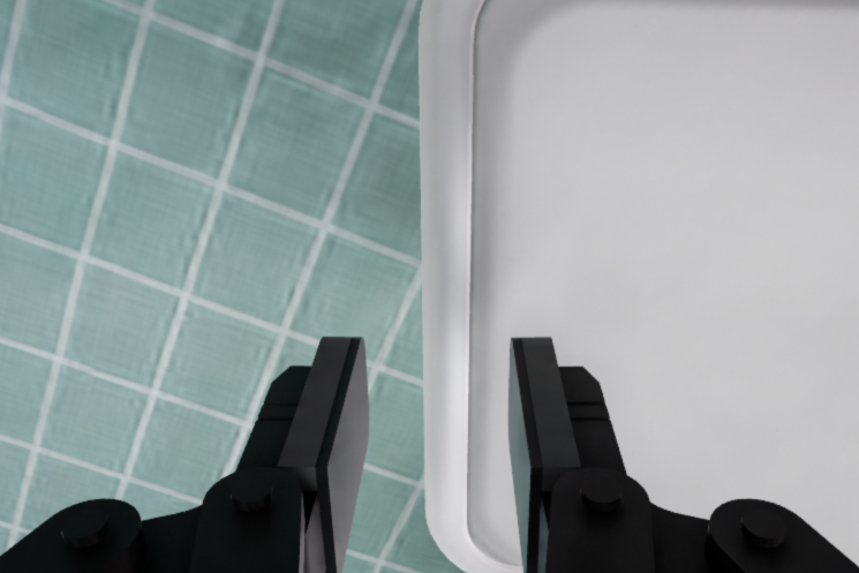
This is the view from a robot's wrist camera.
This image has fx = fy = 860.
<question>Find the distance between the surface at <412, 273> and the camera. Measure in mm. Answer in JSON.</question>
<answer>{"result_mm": 320}</answer>
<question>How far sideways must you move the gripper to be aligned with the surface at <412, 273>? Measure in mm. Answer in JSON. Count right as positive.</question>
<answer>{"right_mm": -15}</answer>
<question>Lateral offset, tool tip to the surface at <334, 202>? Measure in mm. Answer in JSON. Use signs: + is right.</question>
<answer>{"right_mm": -42}</answer>
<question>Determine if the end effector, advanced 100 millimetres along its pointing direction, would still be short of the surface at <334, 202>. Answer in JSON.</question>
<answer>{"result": true}</answer>
